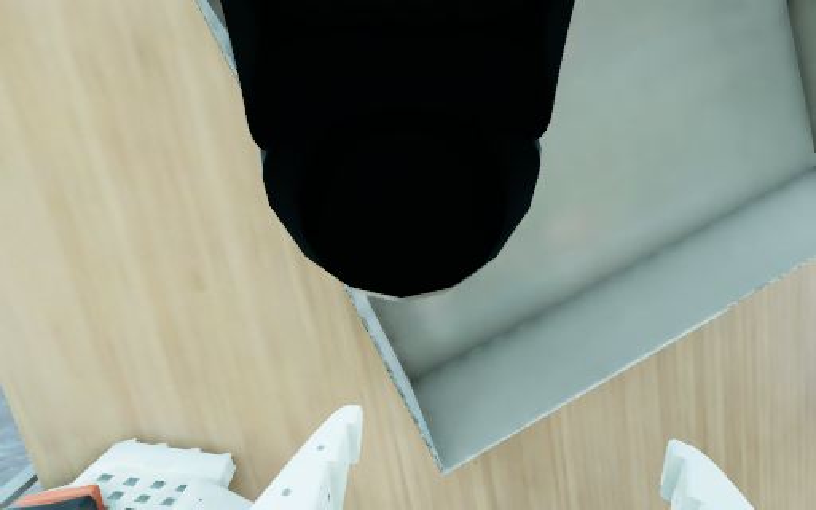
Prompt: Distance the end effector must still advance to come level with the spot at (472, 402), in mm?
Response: 56 mm.

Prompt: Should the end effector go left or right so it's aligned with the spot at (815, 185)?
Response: Right.

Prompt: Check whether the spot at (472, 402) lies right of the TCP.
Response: Yes.

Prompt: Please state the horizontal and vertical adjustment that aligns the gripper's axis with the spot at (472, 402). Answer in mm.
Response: Right by 25 mm / down by 49 mm.

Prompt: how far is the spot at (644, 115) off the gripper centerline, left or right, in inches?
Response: Right by 5.3 in.

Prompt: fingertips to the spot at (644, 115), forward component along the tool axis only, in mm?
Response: 144 mm.

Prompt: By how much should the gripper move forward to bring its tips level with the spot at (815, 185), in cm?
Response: 13.6 cm.

